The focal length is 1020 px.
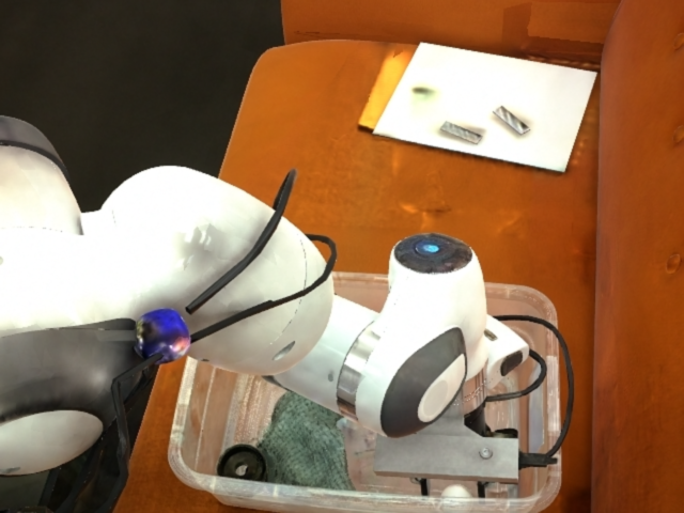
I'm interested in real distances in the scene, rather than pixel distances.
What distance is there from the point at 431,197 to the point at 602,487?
0.49 meters

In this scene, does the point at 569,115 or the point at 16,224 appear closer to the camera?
the point at 16,224

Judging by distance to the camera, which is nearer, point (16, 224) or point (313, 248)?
point (16, 224)

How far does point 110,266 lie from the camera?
570 mm

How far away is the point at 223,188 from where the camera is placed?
1.982ft

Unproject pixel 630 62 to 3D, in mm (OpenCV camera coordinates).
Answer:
(399, -269, 1415)

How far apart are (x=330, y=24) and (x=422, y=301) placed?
0.92 metres

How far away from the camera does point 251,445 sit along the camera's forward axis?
45.76 inches

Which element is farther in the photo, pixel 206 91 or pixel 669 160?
pixel 206 91

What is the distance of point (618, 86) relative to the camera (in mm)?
1437

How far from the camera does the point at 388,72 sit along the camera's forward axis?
160.2 cm

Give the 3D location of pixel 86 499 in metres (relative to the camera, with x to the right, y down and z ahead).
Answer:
(-0.418, 0.397, 1.669)

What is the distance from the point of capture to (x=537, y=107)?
154.2 centimetres

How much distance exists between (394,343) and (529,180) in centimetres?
67.0

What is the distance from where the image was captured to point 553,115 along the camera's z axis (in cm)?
153.1

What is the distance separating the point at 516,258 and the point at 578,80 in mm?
372

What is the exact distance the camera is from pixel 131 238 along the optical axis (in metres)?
0.57
